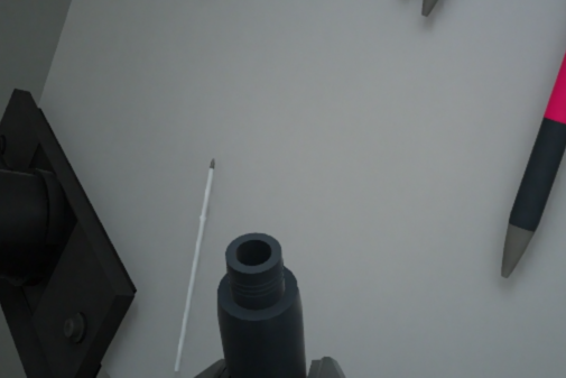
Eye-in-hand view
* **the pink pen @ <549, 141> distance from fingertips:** 17.8 cm
